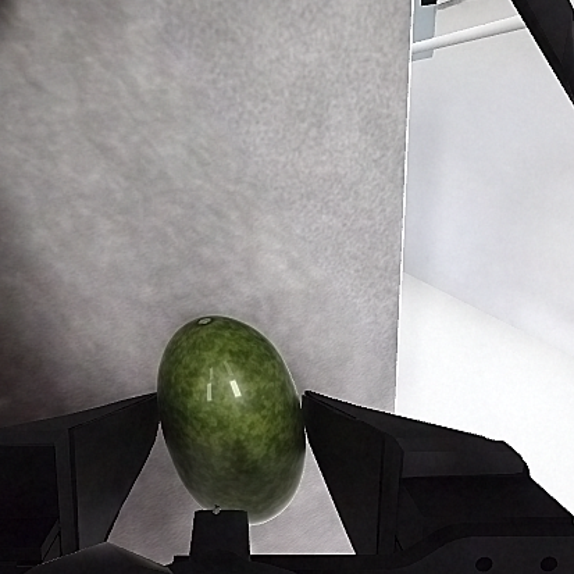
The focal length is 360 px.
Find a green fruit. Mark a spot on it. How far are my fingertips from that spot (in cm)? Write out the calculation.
Where the fingertips would meet: pixel (231, 401), depth ≈ 15.8 cm
Green fruit: pixel (256, 464), depth ≈ 12.3 cm
Ahead = object depth − fingertip depth = 12.3 − 15.8 = -3.5 cm
Right of the fingertips ≈ 0.9 cm
Down from the fingertips ≈ 0.9 cm
Straight-line distance = √(ahead² + right² + down²) = √((-3.5)² + 0.9² + 0.9²) = 3.7 cm
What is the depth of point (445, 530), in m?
0.069
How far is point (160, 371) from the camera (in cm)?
13.7
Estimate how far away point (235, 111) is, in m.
0.156
